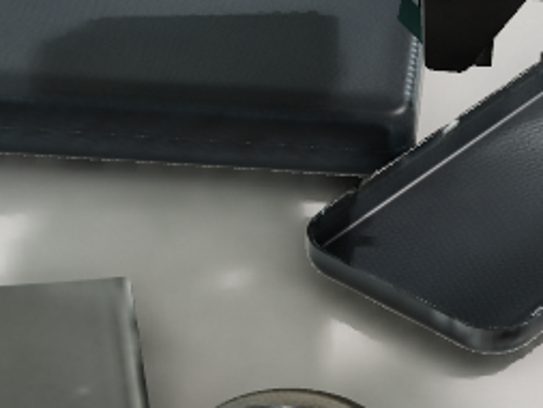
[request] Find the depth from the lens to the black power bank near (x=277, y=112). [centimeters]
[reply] 85.8 cm.
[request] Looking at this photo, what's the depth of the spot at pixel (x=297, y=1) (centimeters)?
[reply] 90.0 cm.
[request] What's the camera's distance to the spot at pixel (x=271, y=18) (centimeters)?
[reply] 89.3 cm.
